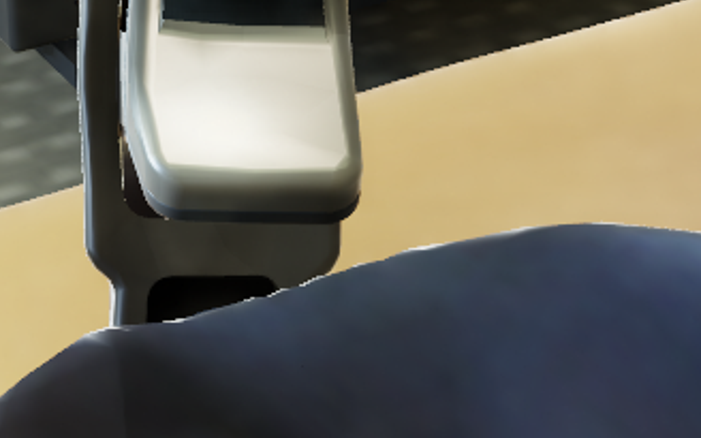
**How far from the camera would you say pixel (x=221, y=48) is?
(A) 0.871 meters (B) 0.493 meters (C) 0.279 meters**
(C)

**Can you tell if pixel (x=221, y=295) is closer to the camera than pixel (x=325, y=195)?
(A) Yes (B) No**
(B)

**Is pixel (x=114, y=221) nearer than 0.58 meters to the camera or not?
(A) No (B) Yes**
(B)

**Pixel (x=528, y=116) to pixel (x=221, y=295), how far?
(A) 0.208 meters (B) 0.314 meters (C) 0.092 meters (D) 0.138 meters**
(D)

